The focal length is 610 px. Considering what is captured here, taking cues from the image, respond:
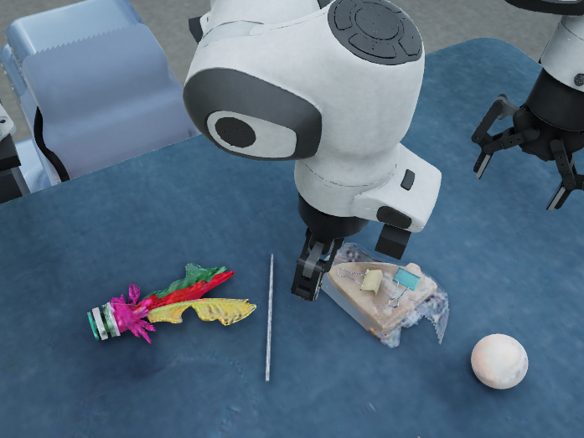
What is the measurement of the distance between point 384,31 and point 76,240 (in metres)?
0.55

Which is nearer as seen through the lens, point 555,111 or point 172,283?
point 555,111

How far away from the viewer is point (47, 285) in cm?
77.2

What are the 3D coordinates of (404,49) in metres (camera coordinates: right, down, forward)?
(0.076, -0.115, 0.421)

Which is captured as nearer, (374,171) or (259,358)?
(374,171)

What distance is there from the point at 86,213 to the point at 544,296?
628 mm

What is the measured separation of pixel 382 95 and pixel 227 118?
11.4 centimetres

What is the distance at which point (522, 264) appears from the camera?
84.1 centimetres

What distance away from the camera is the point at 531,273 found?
2.731 ft

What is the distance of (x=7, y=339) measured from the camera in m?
0.73

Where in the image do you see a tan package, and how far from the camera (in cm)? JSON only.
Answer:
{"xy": [425, 304], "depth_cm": 76.8}

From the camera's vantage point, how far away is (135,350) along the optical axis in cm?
72.8

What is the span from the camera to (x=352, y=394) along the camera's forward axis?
0.71 meters

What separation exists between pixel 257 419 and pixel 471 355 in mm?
276

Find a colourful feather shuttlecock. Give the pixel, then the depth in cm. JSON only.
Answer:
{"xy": [185, 293], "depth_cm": 75.2}

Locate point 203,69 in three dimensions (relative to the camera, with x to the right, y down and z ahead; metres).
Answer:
(-0.064, -0.108, 0.448)

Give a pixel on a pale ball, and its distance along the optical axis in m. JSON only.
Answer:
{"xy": [497, 351], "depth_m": 0.692}

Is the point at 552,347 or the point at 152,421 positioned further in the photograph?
the point at 552,347

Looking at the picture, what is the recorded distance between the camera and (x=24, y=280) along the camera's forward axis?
2.537 feet

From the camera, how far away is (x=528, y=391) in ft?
2.40
